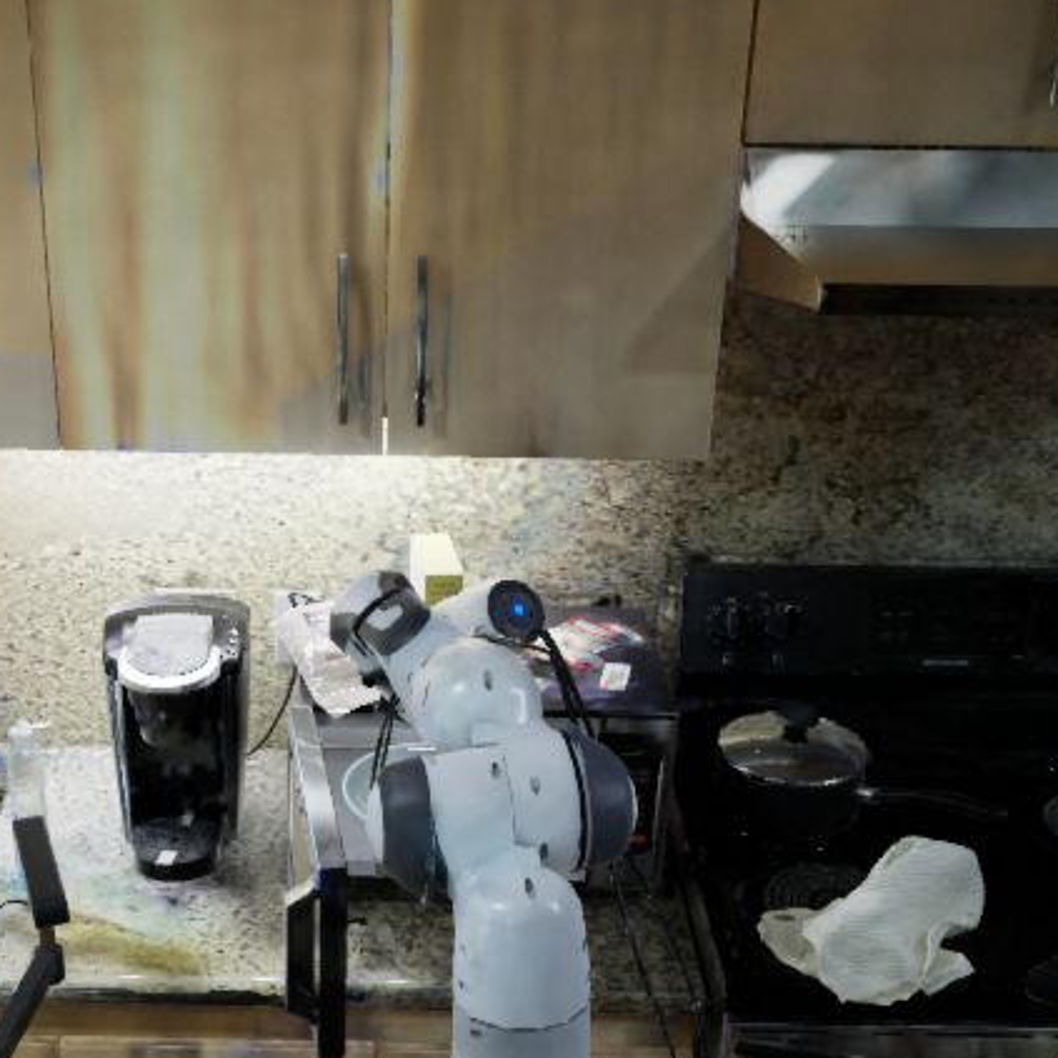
What distance separates the cabinet door at pixel 178,263 from the glass pot lid at pixel 759,751 (m)? No need to be exact.

Roughly 1.0 meters.

What would the glass pot lid at pixel 759,751 measure tip to tip (m)? No need to be exact.

Roughly 0.2 meters.

How far off is the cabinet door at pixel 178,263 from whoever took this picture (m)? No need to be exact.

Roughly 2.1 meters.

